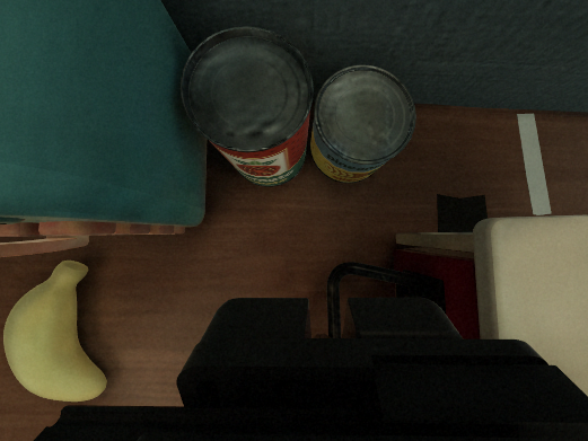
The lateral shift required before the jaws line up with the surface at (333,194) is 1.1 centimetres right.
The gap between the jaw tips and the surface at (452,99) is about 22.4 centimetres.
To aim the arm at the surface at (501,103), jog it 16.3 centimetres right and 15.3 centimetres up.
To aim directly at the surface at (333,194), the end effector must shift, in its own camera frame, up.
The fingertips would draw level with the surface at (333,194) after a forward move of 7.3 centimetres.
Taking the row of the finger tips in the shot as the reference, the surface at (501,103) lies above it.
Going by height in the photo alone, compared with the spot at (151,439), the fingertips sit higher.
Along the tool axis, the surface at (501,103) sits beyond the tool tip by 11.6 centimetres.
